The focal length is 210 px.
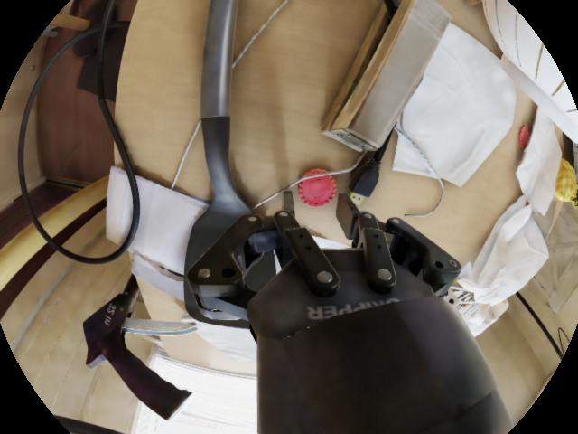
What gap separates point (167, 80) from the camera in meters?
0.123

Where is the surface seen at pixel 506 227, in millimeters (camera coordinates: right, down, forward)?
(336, 16, 204)

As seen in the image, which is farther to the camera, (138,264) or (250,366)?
(250,366)

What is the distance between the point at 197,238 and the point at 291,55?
0.169m

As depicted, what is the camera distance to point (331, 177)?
0.548 feet

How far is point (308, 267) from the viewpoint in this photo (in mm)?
81

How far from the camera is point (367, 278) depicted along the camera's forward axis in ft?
0.272

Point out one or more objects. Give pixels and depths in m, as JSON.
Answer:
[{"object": "white tissue", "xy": [461, 108], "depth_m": 0.137}, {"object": "white paper", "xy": [177, 221], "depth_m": 0.175}, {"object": "box", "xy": [380, 75], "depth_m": 0.097}]

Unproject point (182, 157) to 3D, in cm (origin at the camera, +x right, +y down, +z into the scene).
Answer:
(-8.6, -4.8, 15.3)

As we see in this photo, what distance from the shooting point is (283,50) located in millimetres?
121

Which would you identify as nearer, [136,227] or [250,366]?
[136,227]

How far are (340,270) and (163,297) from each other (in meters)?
0.258

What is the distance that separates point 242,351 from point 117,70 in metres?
1.224

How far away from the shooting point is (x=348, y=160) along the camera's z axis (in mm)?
165

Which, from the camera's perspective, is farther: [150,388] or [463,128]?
[463,128]

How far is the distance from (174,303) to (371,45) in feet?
1.145

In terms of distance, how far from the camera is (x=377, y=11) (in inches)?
4.00

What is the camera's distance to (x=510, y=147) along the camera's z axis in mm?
156
